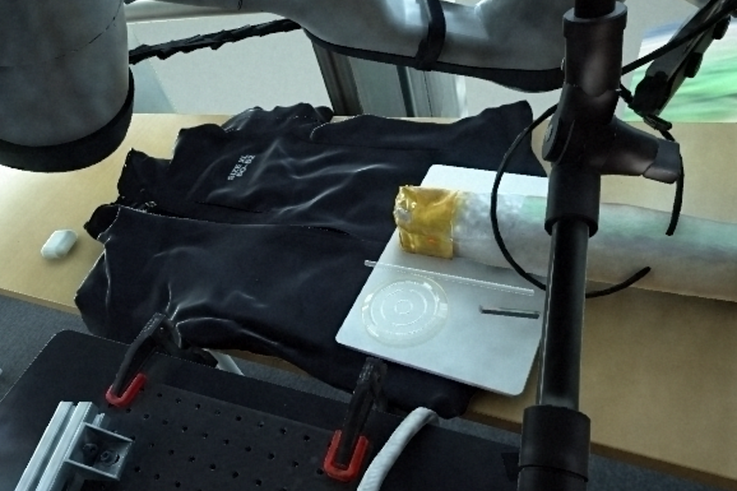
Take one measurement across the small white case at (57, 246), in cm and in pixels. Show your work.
Real size: about 5.5 cm
Endpoints: (49, 257), (70, 229)
Apparent size = sqrt((70 - 49)^2 + (257 - 229)^2) = 35 px
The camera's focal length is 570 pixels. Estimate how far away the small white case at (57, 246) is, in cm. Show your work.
Distance = focal length * real size / apparent size = 570 * 5.5 / 35 = 89.6 cm
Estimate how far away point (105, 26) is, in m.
0.290
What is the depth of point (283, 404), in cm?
56.5
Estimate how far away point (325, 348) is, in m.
0.624
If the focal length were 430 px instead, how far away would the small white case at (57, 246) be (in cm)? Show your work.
Distance = focal length * real size / apparent size = 430 * 5.5 / 35 = 67.6 cm
